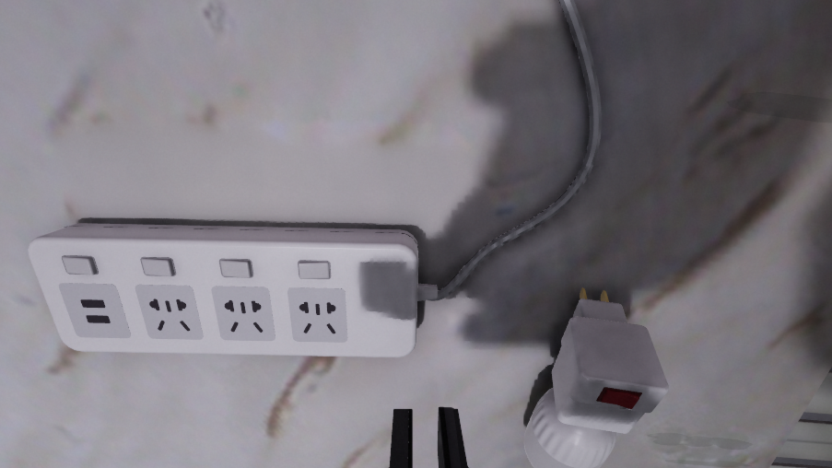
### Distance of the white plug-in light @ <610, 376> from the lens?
About 19.0 cm

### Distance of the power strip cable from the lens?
About 19.5 cm

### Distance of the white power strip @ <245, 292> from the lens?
About 21.9 cm

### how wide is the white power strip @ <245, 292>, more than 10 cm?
No

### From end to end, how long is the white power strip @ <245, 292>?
About 22.1 cm

